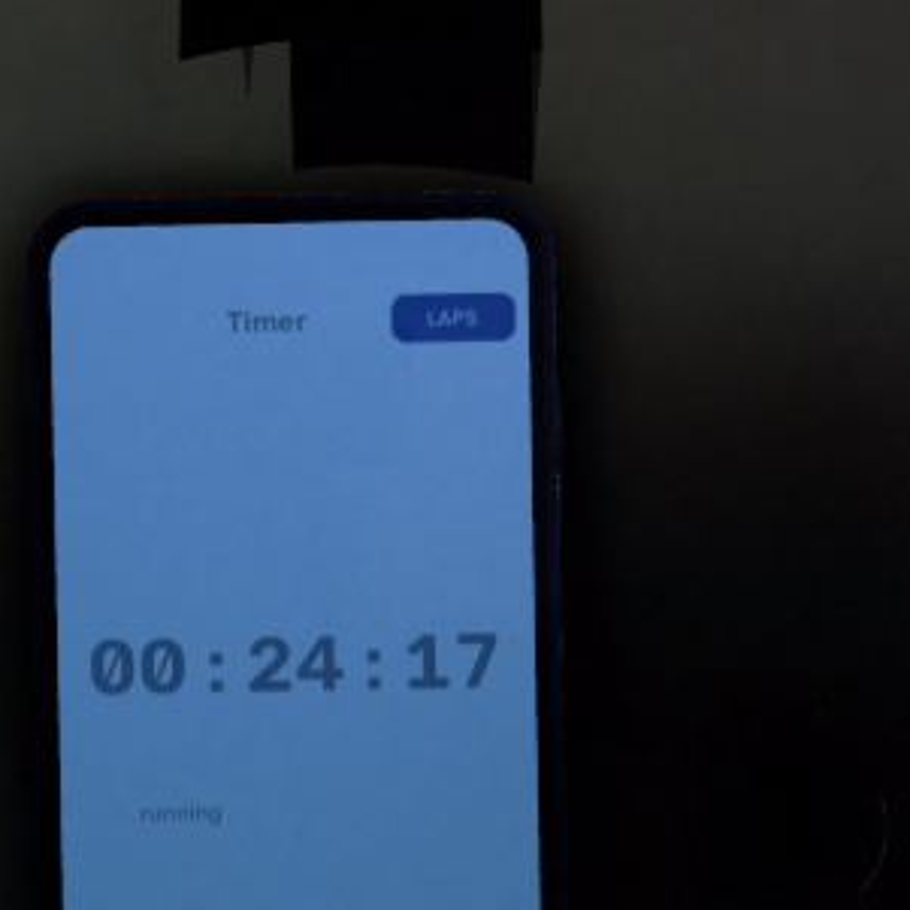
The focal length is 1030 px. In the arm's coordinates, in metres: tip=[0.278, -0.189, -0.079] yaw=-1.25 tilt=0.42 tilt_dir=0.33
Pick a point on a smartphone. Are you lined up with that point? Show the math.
Smartphone: at (231, 433)
Where the gripper would land: (284, 684)
Error right in the image ≈ -0.008 m
Error up in the image ≈ 0.037 m
Image right, in the arm's axes = (cos(yaw), sin(yaw)) = (cos(-1.25), sin(-1.25)) = (0.315, -0.949)
Image up, in the arm's axes = (-sin(yaw), cos(yaw)) = (0.949, 0.315)
Move = error right × image right + error up × image up = -0.008 × (0.315, -0.949) + 0.037 × (0.949, 0.315) = (0.033, 0.019) m
Target = tip + move = (0.278, -0.189) + (0.033, 0.019) = (0.311, -0.170) m
Distance to move = √(0.033² + 0.019²) = 0.038 m
Lined up (within 0.02 m)? 0.038 ≥ 0.02, so no
